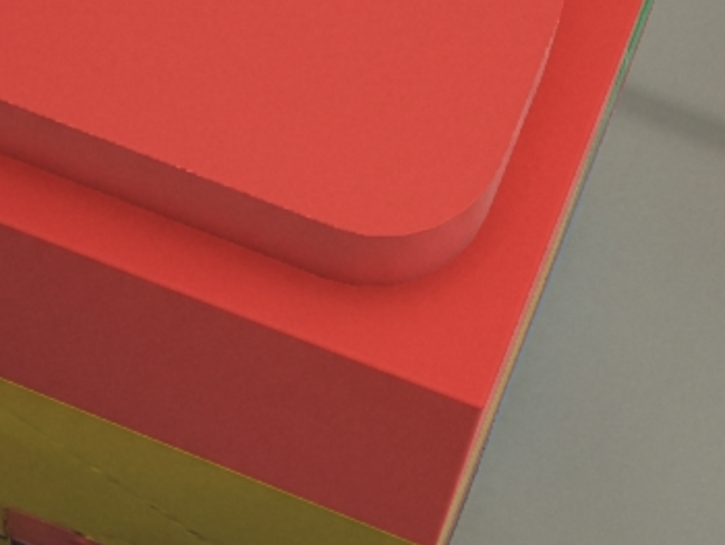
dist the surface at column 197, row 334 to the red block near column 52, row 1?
109 millimetres.
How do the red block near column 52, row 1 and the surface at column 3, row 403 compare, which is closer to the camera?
The red block near column 52, row 1.
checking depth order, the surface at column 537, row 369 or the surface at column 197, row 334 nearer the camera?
The surface at column 197, row 334.
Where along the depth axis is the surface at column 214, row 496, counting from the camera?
1117 millimetres.
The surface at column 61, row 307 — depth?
993 millimetres.
